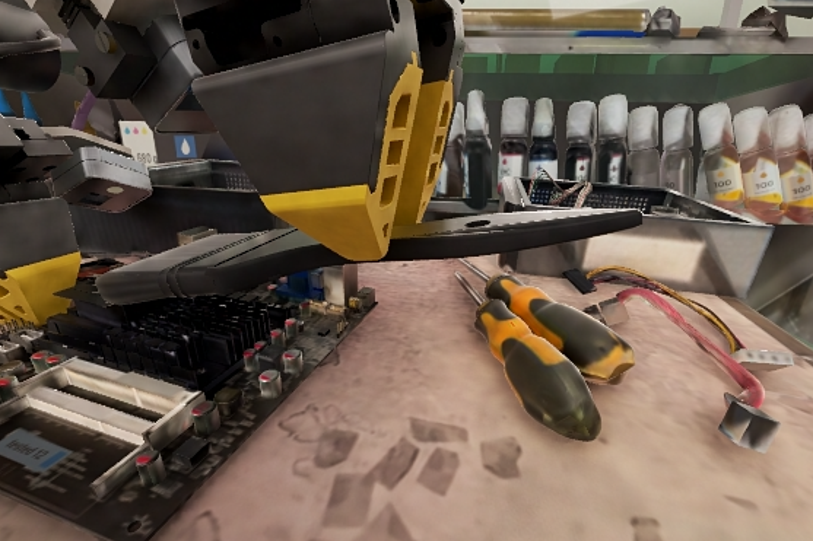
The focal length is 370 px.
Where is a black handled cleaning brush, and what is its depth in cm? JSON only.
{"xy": [504, 234], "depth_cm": 11.8}
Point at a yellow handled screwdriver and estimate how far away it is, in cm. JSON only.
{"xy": [549, 400], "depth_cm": 15.2}
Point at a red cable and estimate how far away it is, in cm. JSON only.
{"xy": [745, 419], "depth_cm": 14.4}
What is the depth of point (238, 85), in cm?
9.7
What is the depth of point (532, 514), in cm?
12.6
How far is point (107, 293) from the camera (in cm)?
15.8
